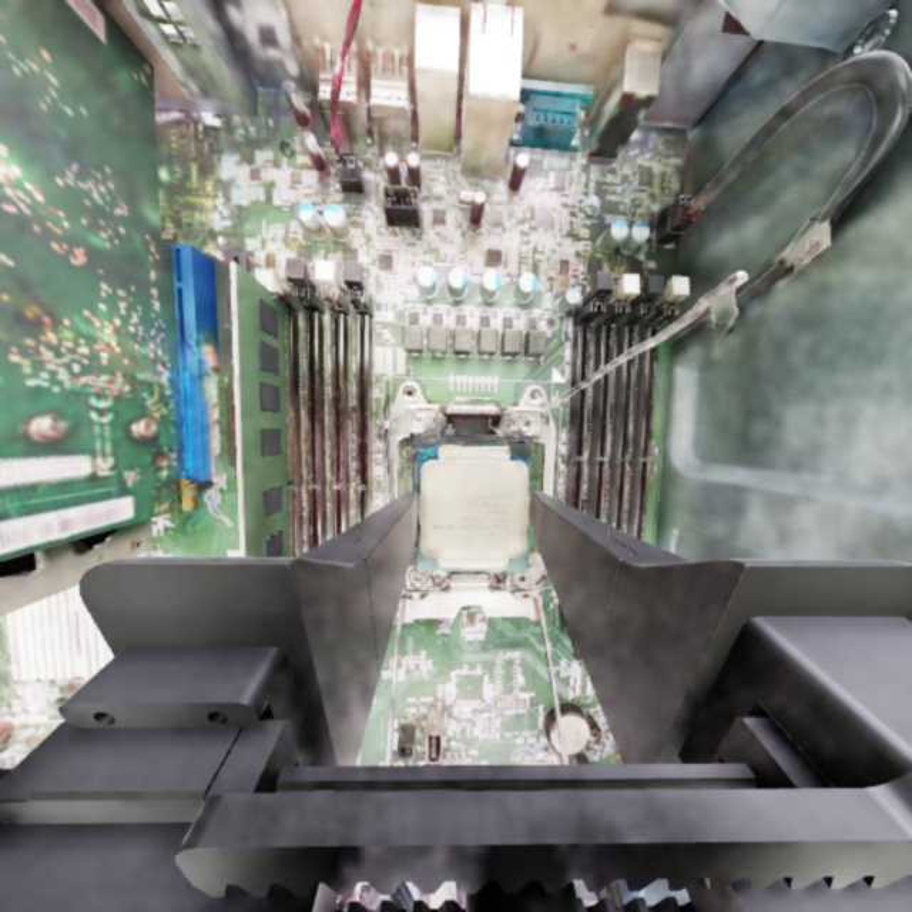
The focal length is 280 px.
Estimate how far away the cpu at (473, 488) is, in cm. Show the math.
Actual size ≈ 5.1 cm
Edges: (473, 443), (473, 571)
Apparent size = 571 - 443 = 128 px
Distance = focal length × actual size / apparent size = 280 × 5.1 / 128 = 11.2 cm
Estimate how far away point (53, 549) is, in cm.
7.7
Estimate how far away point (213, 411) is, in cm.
11.5
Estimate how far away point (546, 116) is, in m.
0.107
